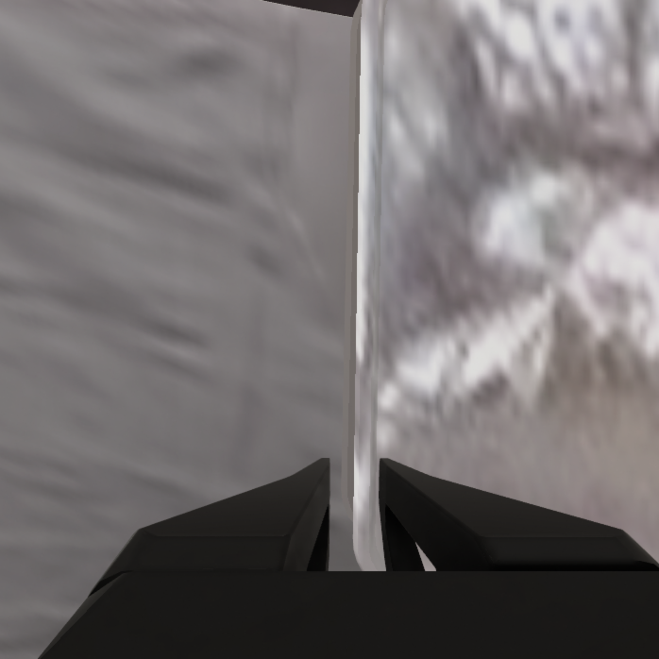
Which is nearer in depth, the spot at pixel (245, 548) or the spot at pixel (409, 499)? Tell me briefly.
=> The spot at pixel (245, 548) is closer.
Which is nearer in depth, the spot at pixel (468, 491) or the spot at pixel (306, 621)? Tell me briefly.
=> The spot at pixel (306, 621) is closer.
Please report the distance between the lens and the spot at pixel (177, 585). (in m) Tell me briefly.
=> About 0.038 m.
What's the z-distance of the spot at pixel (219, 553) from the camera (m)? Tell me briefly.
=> 0.042 m, roughly.
